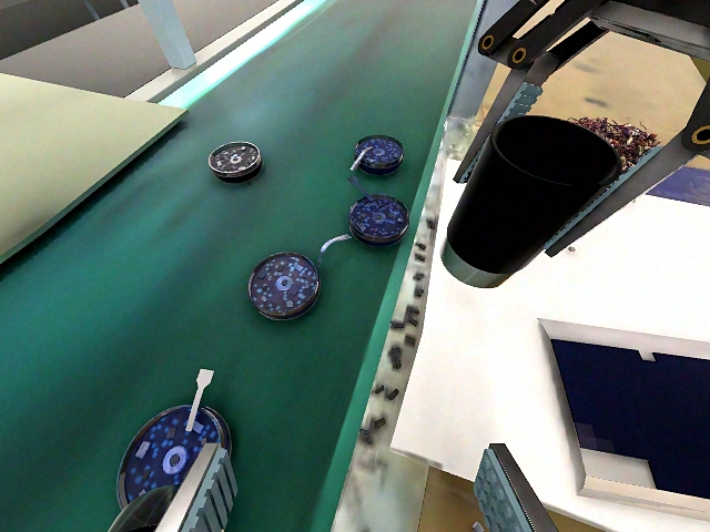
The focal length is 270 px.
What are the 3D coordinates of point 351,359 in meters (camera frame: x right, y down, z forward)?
(-0.004, 0.079, 0.224)

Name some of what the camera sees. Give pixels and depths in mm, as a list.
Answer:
- black cylinder (492, 242): 162 mm

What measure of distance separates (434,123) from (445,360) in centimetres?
36.6

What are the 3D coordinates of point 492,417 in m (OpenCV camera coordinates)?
(0.095, 0.106, 0.188)

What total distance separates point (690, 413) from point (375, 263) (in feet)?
0.791

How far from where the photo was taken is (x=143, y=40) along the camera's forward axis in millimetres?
565

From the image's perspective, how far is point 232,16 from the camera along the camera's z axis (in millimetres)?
648

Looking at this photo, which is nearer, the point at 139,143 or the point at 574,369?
the point at 574,369

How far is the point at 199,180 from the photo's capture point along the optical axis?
343 mm

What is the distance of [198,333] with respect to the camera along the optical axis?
235mm

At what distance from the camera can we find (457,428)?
7.24 inches

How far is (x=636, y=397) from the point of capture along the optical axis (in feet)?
0.599

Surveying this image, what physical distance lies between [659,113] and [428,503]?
1.964 ft

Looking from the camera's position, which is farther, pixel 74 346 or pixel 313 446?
pixel 74 346

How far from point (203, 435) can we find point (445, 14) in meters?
0.972

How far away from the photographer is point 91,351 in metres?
0.224

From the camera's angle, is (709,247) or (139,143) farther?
(139,143)

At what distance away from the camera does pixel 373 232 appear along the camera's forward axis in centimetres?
27.9
